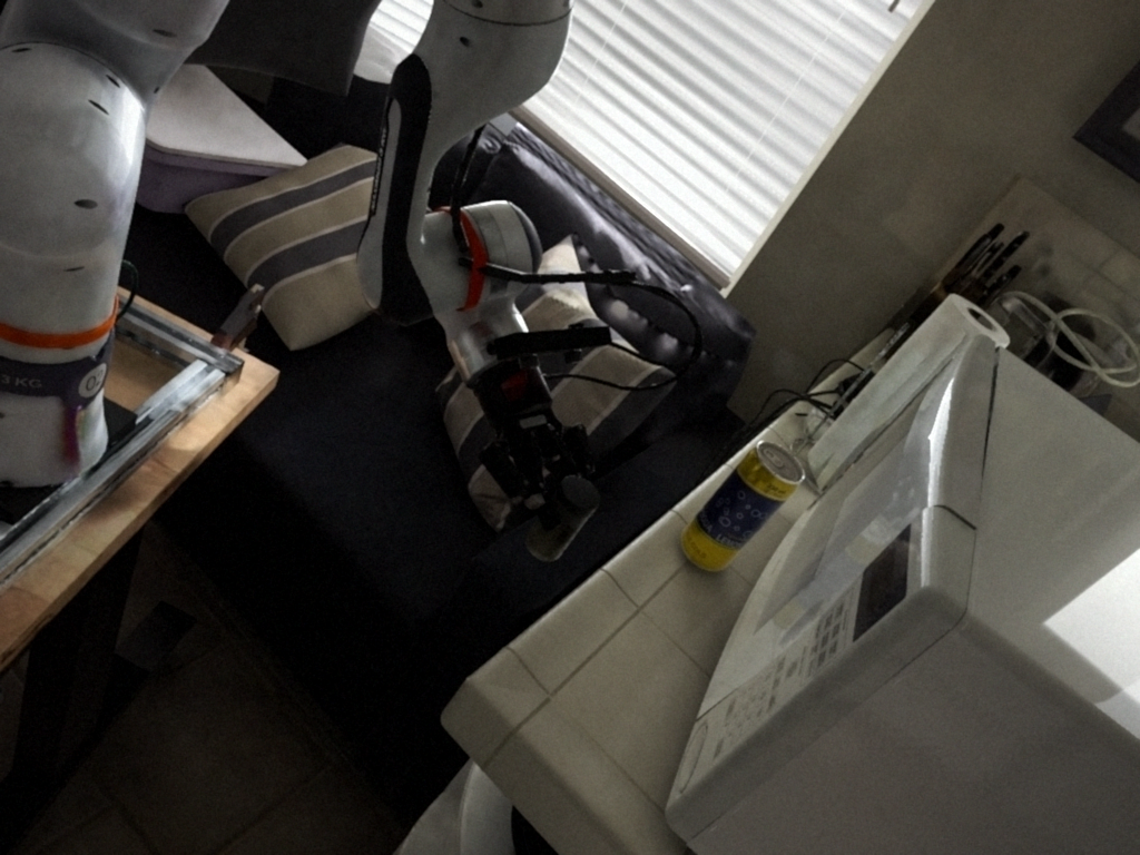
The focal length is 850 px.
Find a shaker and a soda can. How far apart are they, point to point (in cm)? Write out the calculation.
Shaker: at (557, 544), depth ≈ 88.3 cm
Soda can: at (729, 514), depth ≈ 85.2 cm
Difference across the image ≈ 17.7 cm
Depth difference = 88.3 − 85.2 = 3.1 cm
Distance = √(difference across the image² + depth difference²) = √(17.7² + 3.1²) = 18.0 cm
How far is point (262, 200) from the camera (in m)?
1.63
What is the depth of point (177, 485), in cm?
93.7
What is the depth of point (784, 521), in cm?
104.1
